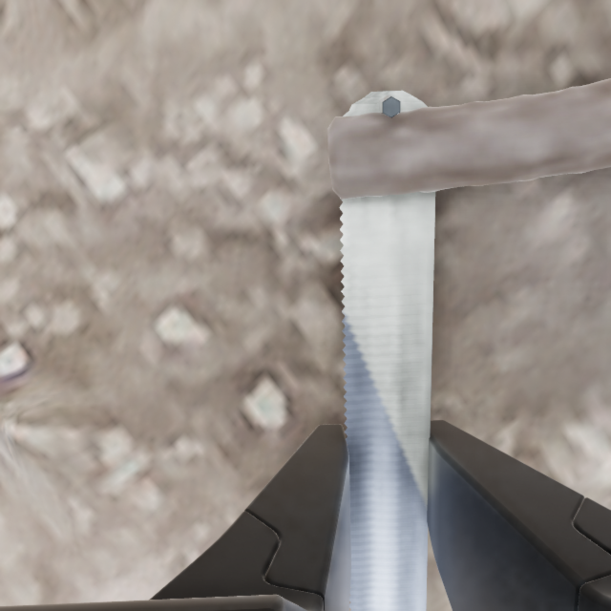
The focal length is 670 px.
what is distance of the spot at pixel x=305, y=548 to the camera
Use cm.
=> 6.5 cm.
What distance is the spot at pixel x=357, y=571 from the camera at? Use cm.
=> 10.6 cm.
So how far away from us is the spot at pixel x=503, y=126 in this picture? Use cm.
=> 7.9 cm.
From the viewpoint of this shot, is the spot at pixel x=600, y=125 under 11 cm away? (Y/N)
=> Y.
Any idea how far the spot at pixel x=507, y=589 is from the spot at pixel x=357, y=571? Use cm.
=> 3.8 cm.
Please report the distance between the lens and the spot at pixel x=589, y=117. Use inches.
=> 3.1 in.
